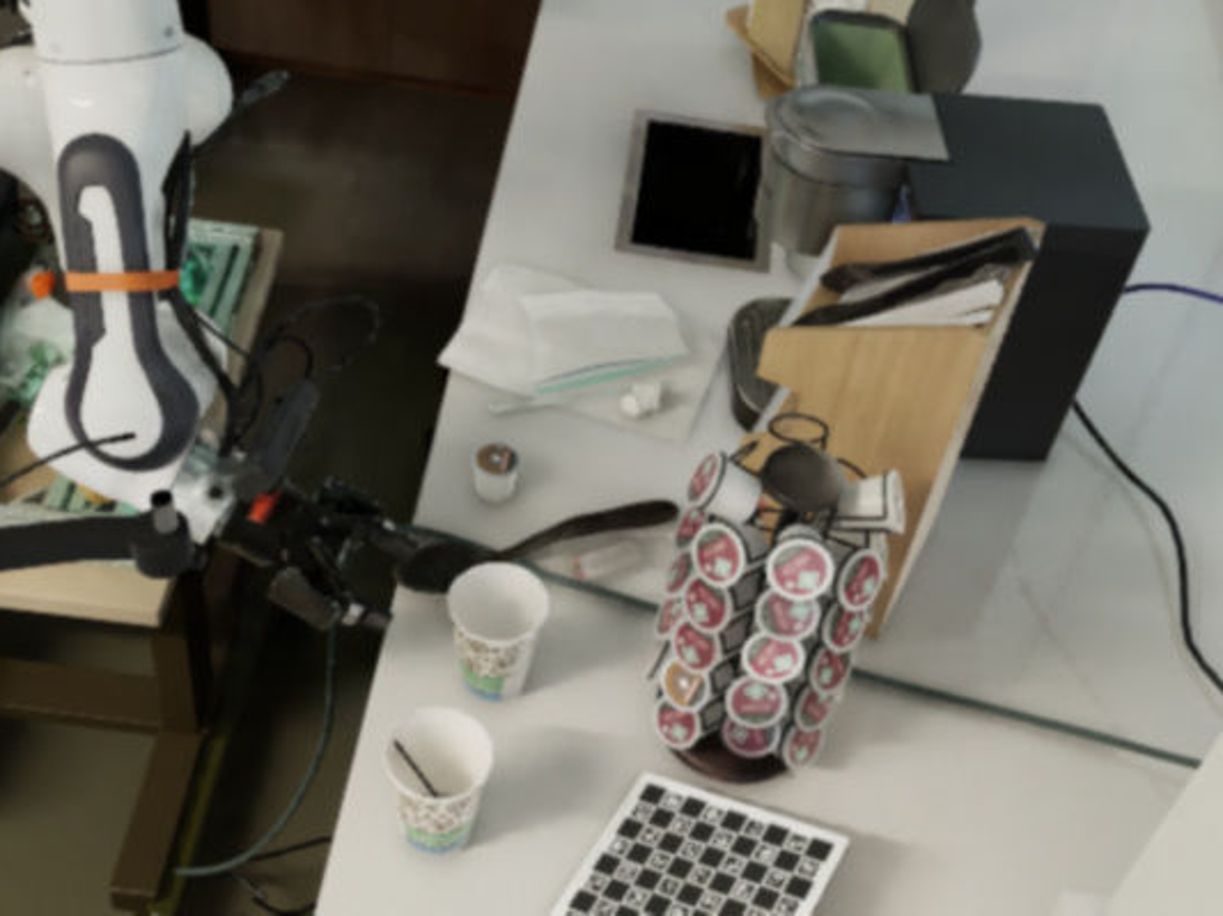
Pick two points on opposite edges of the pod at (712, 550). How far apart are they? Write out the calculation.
Physical span ≈ 5.0 cm
Opposite edges: (695, 535), (741, 576)
Span in the image = √((741 - 695)² + (576 - 535)²) = 62 px
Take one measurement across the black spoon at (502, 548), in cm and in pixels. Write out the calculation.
Physical span ≈ 26.7 cm
Opposite edges: (399, 583), (649, 500)
Span in the image = √((649 - 399)² + (583 - 500)²) = 263 px
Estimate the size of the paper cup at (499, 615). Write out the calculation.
Physical span ≈ 13.1 cm
Opposite edges: (499, 562), (499, 702)
Span in the image = 702 - 562 = 140 px
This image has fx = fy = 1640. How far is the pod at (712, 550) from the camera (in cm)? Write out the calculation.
Depth = focal length · physical span / span in the image = 1640 · 5.0 / 62 = 132.3 cm
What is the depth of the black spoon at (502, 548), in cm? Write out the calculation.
Depth = focal length · physical span / span in the image = 1640 · 26.7 / 263 = 166.5 cm
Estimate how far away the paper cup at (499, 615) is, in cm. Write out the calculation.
Depth = focal length · physical span / span in the image = 1640 · 13.1 / 140 = 153.5 cm
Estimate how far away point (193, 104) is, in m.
1.551
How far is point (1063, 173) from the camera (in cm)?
158.4
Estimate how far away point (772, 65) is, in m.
2.175
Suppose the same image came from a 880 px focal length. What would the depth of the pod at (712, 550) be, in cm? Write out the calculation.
Depth = focal length · physical span / span in the image = 880 · 5.0 / 62 = 71.0 cm
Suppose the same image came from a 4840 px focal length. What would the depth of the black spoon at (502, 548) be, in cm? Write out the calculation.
Depth = focal length · physical span / span in the image = 4840 · 26.7 / 263 = 491.4 cm
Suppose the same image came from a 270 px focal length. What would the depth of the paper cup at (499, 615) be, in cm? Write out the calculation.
Depth = focal length · physical span / span in the image = 270 · 13.1 / 140 = 25.3 cm
